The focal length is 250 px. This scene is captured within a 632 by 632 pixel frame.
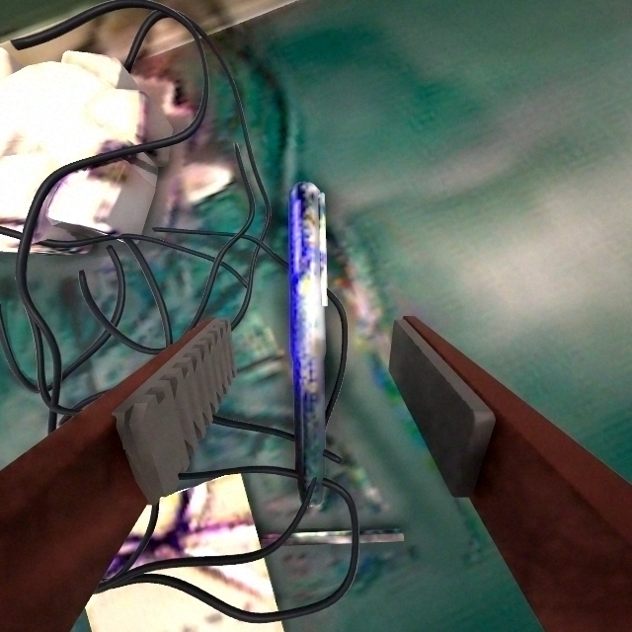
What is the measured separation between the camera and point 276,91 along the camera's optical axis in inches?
4.92

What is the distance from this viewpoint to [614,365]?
11.3 cm

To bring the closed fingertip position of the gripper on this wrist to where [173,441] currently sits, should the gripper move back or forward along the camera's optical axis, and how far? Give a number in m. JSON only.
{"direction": "back", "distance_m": 0.033}

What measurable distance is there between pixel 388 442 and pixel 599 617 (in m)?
0.092

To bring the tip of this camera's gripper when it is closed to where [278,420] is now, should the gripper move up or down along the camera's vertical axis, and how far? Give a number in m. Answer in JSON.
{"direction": "down", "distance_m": 0.038}

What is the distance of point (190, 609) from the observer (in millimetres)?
102

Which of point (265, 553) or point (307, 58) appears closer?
point (265, 553)

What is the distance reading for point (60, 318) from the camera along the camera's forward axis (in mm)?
115

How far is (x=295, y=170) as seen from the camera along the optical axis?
0.121 metres

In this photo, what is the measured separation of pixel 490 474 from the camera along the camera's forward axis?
37 millimetres

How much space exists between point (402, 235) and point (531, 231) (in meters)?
0.063

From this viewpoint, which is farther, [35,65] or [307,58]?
[307,58]

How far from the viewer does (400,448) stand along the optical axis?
0.359ft

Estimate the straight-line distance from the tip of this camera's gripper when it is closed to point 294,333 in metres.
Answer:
0.025

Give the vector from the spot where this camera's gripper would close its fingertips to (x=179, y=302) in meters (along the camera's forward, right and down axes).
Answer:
(0.038, -0.063, -0.016)

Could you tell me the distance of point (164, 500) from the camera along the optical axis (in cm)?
10.5

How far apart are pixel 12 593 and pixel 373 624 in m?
0.141

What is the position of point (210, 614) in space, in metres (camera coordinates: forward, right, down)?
(0.102, -0.044, 0.124)

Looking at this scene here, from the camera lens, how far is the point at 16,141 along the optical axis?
0.326 feet

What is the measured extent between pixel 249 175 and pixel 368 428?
13.3cm

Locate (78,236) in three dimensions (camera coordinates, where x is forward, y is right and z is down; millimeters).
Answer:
(109, -106, -35)

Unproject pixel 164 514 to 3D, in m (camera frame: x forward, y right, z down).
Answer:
(0.105, -0.065, 0.085)

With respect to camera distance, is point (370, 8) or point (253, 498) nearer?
point (253, 498)

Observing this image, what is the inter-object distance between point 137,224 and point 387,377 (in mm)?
136

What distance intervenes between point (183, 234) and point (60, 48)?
122 millimetres
